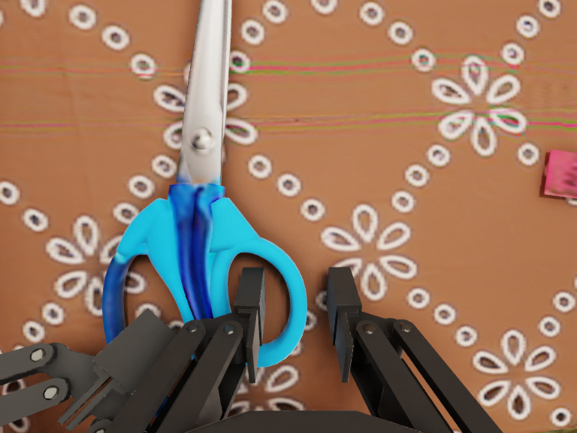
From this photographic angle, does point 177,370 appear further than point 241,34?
No

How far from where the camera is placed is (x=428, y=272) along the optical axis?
0.115 meters

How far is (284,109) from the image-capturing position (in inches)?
4.29

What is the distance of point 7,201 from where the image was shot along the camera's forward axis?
0.350 ft

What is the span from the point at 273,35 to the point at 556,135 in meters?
0.118

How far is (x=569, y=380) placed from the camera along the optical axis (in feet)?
0.393

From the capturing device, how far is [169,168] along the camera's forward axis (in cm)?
10.8

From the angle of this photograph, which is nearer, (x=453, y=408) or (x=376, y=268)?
(x=453, y=408)

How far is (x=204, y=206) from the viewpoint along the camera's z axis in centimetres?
10.0

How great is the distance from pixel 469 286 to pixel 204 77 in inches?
5.06

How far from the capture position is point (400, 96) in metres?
0.111

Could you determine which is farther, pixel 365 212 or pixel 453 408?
pixel 365 212

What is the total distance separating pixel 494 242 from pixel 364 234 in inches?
2.09

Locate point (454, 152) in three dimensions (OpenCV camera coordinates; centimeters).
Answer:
(6.5, -2.5, 11.3)

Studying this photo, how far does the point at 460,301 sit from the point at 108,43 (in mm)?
167

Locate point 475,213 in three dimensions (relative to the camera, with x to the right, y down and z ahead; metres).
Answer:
(0.074, -0.001, 0.115)

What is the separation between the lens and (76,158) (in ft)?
0.349
